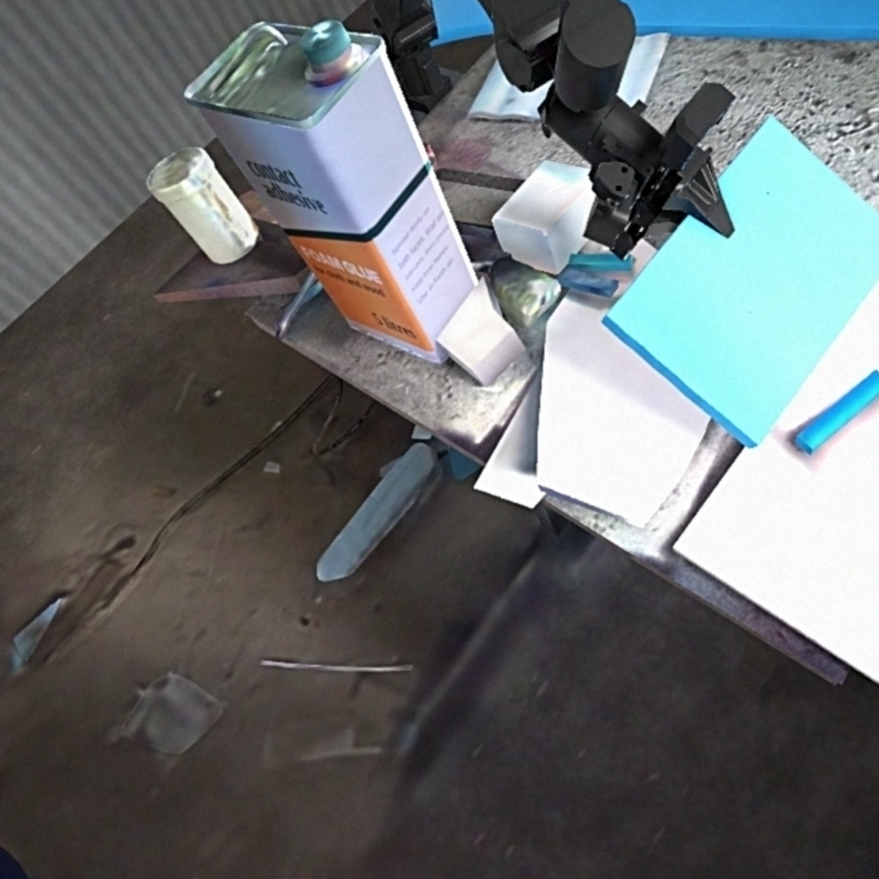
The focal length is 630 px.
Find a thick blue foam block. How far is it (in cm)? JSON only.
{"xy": [794, 275], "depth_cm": 60.0}
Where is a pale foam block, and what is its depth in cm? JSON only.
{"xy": [472, 324], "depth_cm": 73.0}
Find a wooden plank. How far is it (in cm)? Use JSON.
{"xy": [275, 267], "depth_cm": 87.8}
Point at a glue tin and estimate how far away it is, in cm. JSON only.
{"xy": [397, 225], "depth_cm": 61.6}
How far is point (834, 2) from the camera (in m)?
0.846
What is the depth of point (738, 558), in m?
0.574
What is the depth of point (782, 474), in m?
0.597
